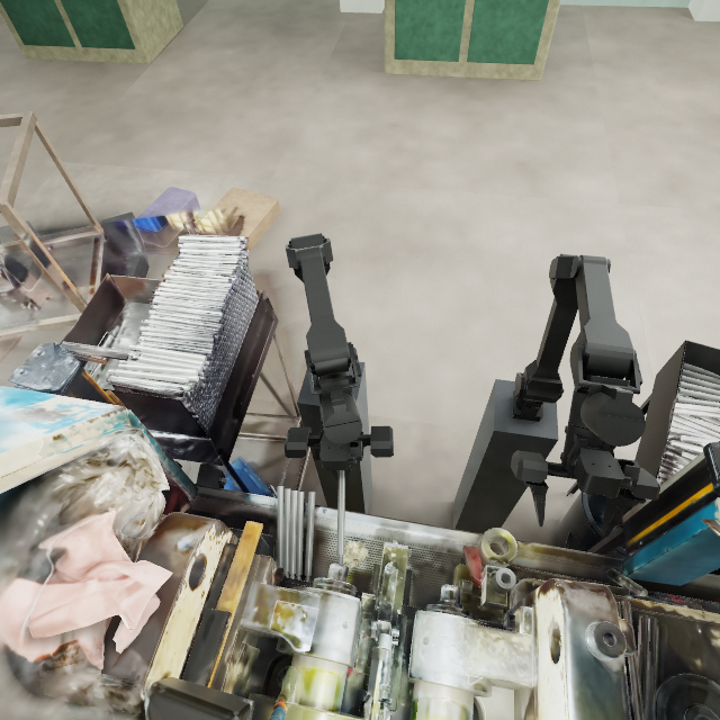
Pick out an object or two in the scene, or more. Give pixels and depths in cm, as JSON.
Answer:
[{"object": "machine component", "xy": [244, 665], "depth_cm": 68.8}, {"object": "pink cloth rag", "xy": [79, 594], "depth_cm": 50.7}]

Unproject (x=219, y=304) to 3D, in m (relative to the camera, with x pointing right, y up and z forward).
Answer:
(-0.304, 0.121, 1.056)

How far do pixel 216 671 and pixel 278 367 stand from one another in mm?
1684

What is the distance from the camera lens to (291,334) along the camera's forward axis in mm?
2368

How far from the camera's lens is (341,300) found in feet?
8.14

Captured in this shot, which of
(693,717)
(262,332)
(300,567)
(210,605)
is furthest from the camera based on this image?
(262,332)

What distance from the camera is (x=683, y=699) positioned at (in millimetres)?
551

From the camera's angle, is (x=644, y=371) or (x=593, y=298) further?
(x=644, y=371)

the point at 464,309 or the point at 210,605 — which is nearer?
the point at 210,605

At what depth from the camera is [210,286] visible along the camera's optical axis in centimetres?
108.1

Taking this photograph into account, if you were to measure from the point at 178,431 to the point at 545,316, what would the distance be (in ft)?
6.13

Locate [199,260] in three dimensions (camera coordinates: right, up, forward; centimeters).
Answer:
(-36.9, 22.9, 111.9)

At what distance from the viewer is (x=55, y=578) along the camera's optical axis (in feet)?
1.72

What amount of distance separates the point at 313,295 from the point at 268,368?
151.2 cm

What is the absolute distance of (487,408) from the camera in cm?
124.8

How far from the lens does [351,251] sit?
2.69 m

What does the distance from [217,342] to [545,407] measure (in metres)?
0.75

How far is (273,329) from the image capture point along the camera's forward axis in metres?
1.35
